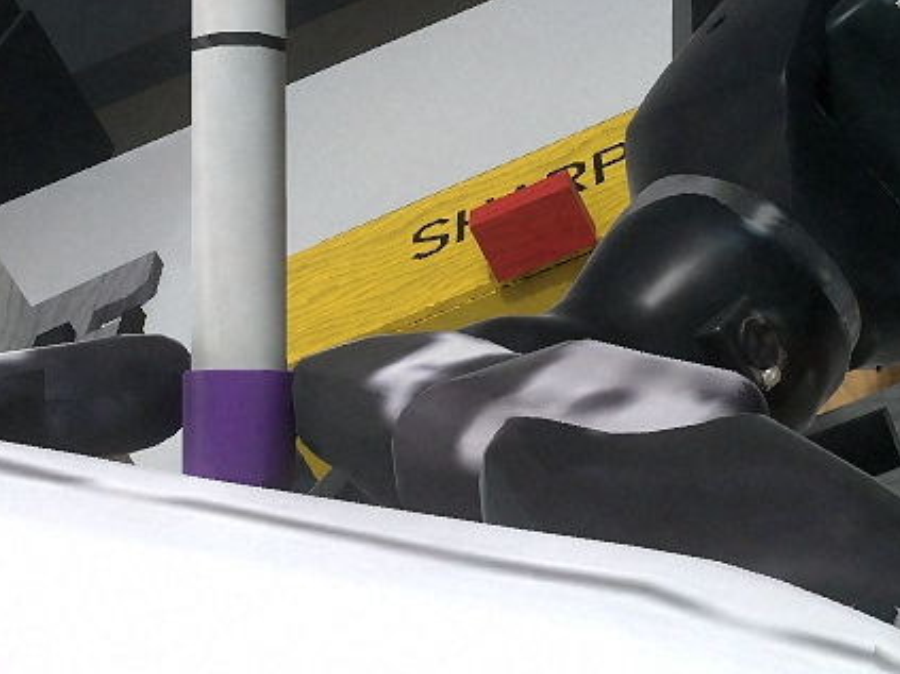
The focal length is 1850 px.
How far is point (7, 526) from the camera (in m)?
0.108
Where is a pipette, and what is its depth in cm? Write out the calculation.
Location: (226, 20)
Opposite edges: (192, 124), (287, 124)
Size in the image = 287 - 192 = 95 px
True size: about 1.0 cm
Depth = focal length * true size / size in the image = 1850 * 1.0 / 95 = 19.5 cm
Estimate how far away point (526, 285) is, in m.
0.589
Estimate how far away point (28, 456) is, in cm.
12.4
